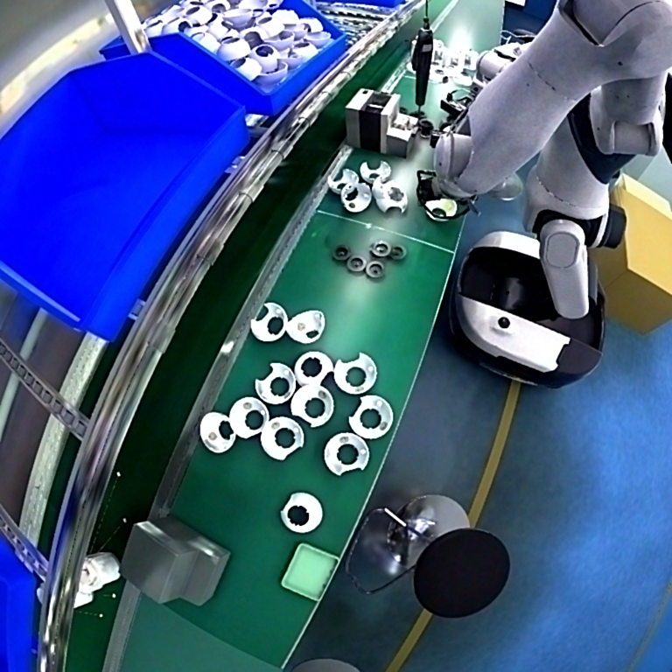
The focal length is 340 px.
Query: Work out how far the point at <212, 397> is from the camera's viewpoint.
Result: ~640 mm
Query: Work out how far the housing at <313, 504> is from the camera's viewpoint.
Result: ~539 mm
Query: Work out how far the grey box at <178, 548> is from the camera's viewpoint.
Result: ~446 mm
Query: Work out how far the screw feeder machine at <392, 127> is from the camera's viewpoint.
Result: ~774 mm
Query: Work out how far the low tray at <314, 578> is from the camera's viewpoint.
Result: ~504 mm
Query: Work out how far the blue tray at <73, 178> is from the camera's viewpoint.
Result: ~573 mm
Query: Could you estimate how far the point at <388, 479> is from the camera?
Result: ~1342 mm
